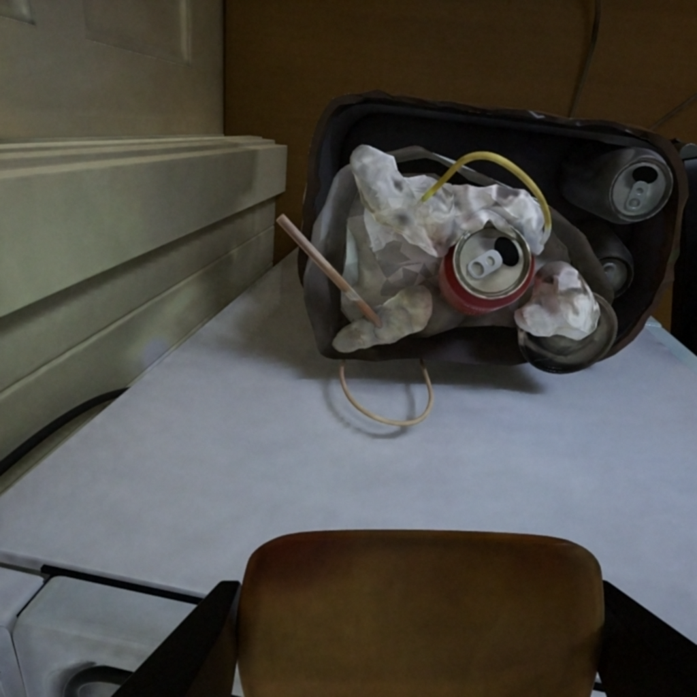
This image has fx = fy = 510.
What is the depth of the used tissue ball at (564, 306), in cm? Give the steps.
Physical size ≈ 5.5 cm
Endpoints: (533, 289), (596, 324)
Size in pixels = √((596 - 533)² + (324 - 289)²) = 72 px
Depth = focal length × physical size / size in pixels = 510 × 5.5 / 72 = 39.0 cm
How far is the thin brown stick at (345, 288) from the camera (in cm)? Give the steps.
Physical size ≈ 11.7 cm
Endpoints: (279, 216), (381, 327)
Size in pixels = √((381 - 279)² + (327 - 216)²) = 151 px
Depth = focal length × physical size / size in pixels = 510 × 11.7 / 151 = 39.5 cm
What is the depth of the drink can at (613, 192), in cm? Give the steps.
Physical size ≈ 6.9 cm
Endpoints: (609, 221), (620, 145)
Size in pixels = √((620 - 609)² + (221 - 145)²) = 77 px
Depth = focal length × physical size / size in pixels = 510 × 6.9 / 77 = 45.7 cm
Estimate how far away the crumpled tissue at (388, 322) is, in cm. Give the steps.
Physical size ≈ 8.5 cm
Endpoints: (341, 351), (431, 298)
Size in pixels = √((431 - 341)² + (351 - 298)²) = 104 px
Depth = focal length × physical size / size in pixels = 510 × 8.5 / 104 = 41.7 cm
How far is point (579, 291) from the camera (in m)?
0.385
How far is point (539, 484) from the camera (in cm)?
35.7
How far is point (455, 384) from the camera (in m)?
0.485
